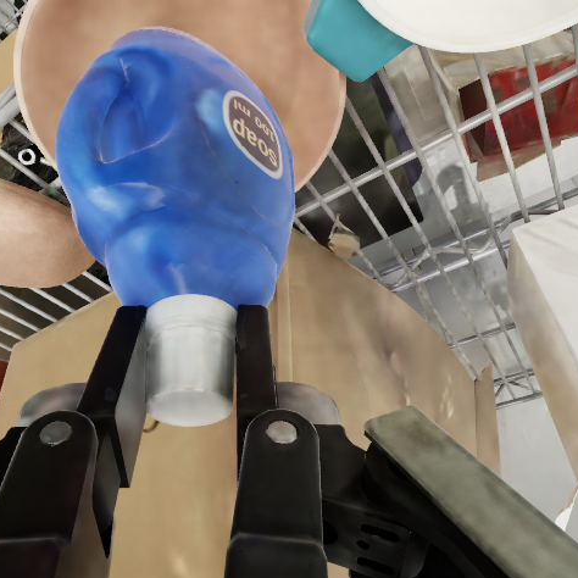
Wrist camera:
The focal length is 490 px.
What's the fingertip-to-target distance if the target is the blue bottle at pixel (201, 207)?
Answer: The blue bottle at pixel (201, 207) is 3.2 cm away.
